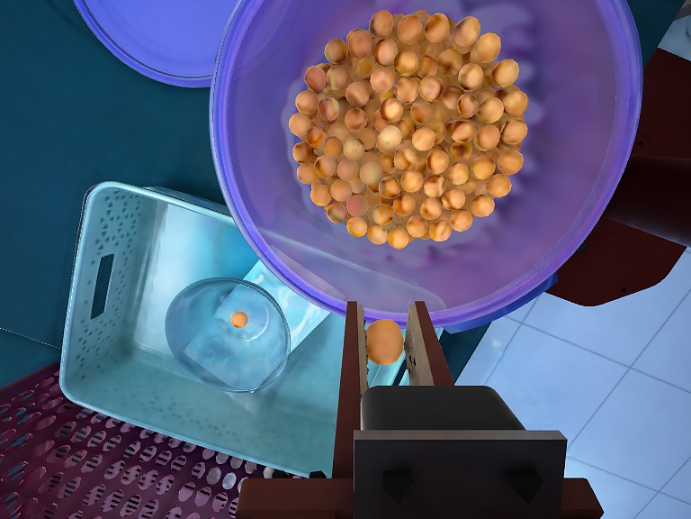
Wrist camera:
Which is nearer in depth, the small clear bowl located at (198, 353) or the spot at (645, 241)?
The small clear bowl located at (198, 353)
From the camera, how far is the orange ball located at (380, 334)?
14 cm
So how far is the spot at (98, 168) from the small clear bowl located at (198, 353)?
21 cm
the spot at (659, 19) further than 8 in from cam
Yep
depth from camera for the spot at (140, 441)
39 cm
